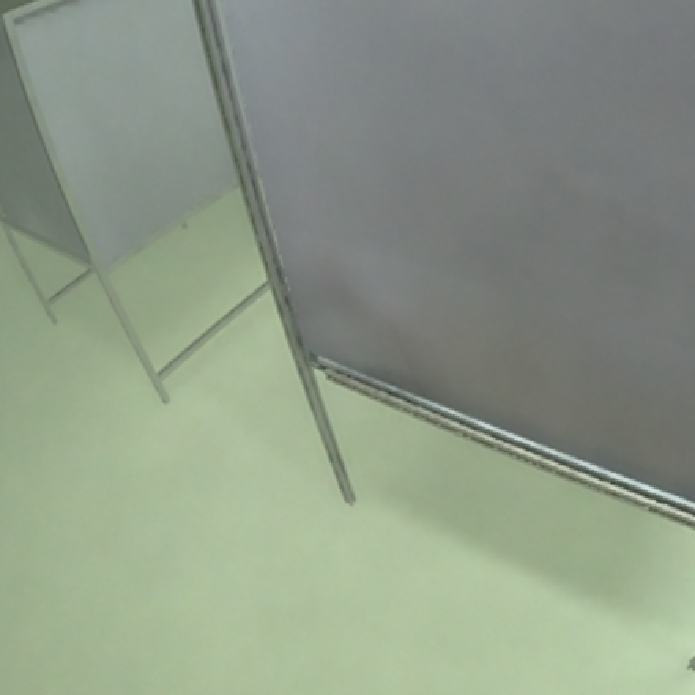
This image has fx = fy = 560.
<question>How far do you reckon the surface at <683, 210> is from the surface at <661, 460>, in metres?</question>
<answer>About 0.494 m apart.</answer>
<question>How far do you reckon the surface at <632, 328> is from the surface at <314, 315>, in metres?</question>
<answer>About 0.714 m apart.</answer>
<question>How far do you reckon the surface at <275, 98> is from the surface at <349, 257>, in metres?</question>
<answer>About 0.332 m apart.</answer>
